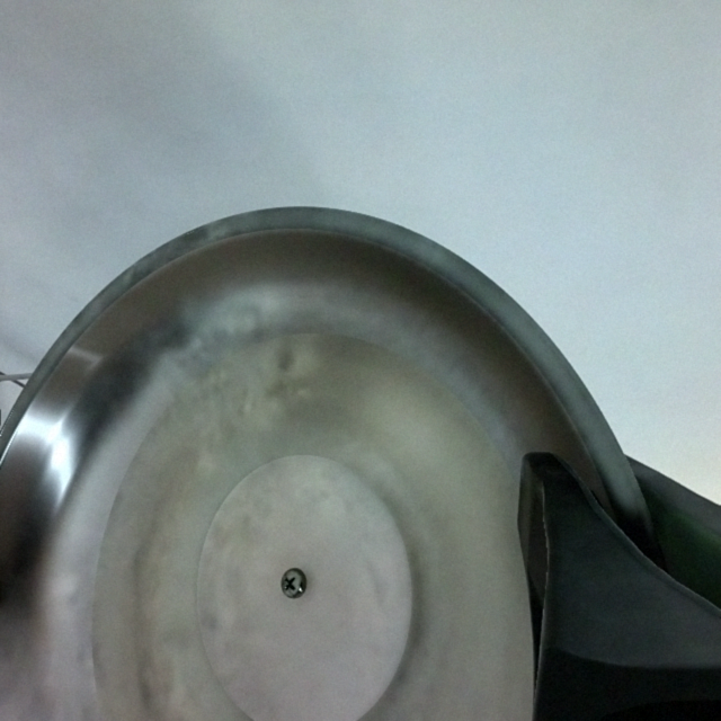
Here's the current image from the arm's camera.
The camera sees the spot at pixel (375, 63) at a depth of 6.9 inches.
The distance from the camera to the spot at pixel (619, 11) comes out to 6.1 inches.
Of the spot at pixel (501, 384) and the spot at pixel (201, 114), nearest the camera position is the spot at pixel (501, 384).
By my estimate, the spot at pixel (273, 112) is 7.6 inches from the camera.
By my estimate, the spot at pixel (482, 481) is 5.6 inches from the camera.
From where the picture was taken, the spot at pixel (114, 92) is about 7.6 inches away.
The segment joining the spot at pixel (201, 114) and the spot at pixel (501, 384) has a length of 6.0 inches.
